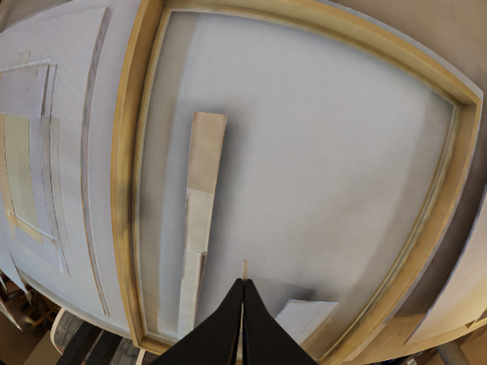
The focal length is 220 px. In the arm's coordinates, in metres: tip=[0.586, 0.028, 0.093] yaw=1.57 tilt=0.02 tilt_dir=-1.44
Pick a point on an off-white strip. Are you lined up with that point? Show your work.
Off-white strip: pixel (196, 190)
Going straight down, the gripper lands at: (246, 258)
Gap right in the image ≈ -0.027 m
Gap up in the image ≈ 0.042 m
Image right, in the arm's axes = (cos(yaw), sin(yaw)) = (cos(1.57), sin(1.57)) = (0.001, 1.000)
Image up, in the arm's axes = (-sin(yaw), cos(yaw)) = (-1.000, 0.001)
Move = gap right × image right + gap up × image up = -0.027 × (0.001, 1.000) + 0.042 × (-1.000, 0.001) = (-0.042, -0.027) m
Target = tip + move = (0.586, 0.028) + (-0.042, -0.027) = (0.544, 0.001) m
Length of the move = √((-0.042)² + (-0.027)²) = 0.050 m
Lined up (within 0.02 m)? 0.050 ≥ 0.02, so no
